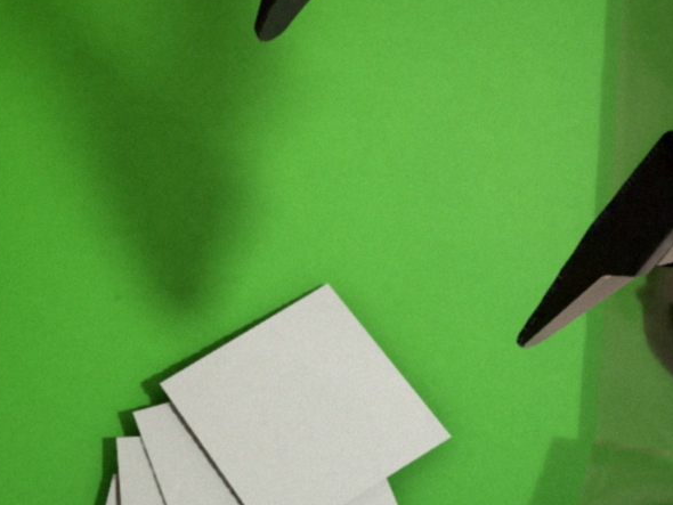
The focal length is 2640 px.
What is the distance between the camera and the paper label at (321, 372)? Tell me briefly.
60.9cm from the camera.
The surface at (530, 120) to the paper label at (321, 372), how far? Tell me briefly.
It comes to 8.7cm.
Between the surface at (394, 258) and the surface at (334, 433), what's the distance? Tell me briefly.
Roughly 5.1cm in a straight line.
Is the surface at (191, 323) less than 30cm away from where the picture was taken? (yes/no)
No
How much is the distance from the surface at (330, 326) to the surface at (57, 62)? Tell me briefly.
~10.1cm
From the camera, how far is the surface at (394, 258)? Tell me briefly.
62.8cm.
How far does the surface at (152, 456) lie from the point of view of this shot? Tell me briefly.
The camera is 59.7cm from the surface at (152, 456).
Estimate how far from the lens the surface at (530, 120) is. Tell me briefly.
Depth: 64.6cm.
